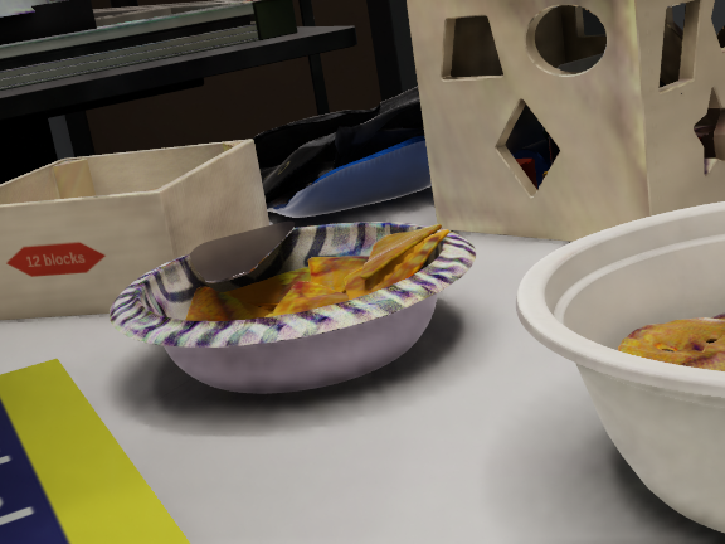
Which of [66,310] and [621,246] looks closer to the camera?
[621,246]

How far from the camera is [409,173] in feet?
2.23

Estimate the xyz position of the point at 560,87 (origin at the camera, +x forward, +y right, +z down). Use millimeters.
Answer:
(513, 97, -90)

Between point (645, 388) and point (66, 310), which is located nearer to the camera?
point (645, 388)

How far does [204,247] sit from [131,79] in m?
0.40

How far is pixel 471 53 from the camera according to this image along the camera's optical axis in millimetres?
594

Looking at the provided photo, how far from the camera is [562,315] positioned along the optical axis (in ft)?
0.97

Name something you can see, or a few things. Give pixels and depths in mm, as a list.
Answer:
- orange chip (398,246): 444 mm

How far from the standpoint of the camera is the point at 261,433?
1.230 feet

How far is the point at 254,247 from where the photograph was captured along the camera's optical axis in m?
0.45

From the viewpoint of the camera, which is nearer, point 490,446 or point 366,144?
point 490,446

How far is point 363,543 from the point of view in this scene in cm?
29.4

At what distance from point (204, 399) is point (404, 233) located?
0.385ft

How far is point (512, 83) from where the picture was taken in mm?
533

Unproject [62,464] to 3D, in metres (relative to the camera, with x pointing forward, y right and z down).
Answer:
(0.267, -0.076, 0.048)

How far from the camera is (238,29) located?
0.94 meters

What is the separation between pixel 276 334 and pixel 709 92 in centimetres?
28.5

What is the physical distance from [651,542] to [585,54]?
432 millimetres
